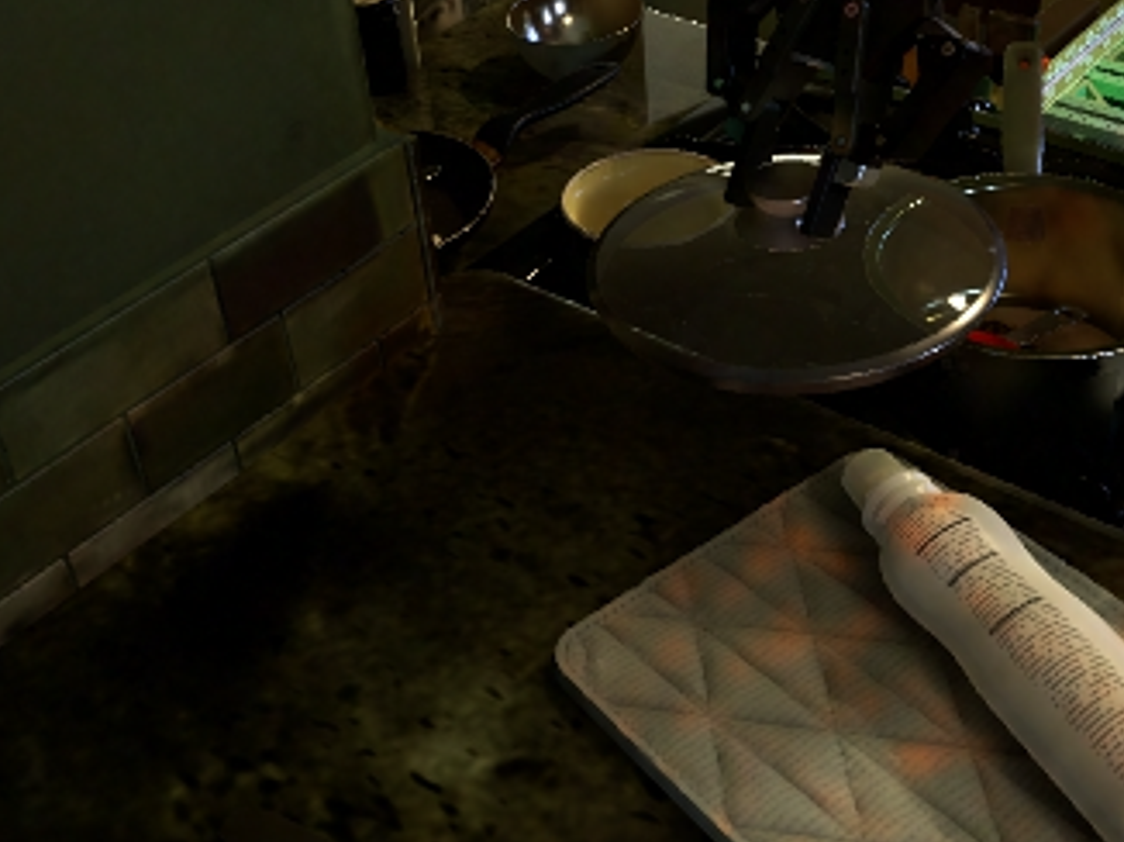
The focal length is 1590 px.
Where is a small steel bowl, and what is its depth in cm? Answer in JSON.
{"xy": [584, 15], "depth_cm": 146.4}
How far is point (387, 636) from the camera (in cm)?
67.8
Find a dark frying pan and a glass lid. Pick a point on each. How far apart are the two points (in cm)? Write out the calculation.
Dark frying pan: pixel (463, 170), depth ≈ 128.3 cm
Glass lid: pixel (918, 263), depth ≈ 70.8 cm
Gap in the image plane ≈ 21.8 cm
Depth gap = 128.3 - 70.8 = 57.5 cm
Distance = √(gap in the image plane² + depth gap²) = √(21.8² + 57.5²) = 61.5 cm
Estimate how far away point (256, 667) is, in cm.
67.3
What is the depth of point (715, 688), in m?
0.625
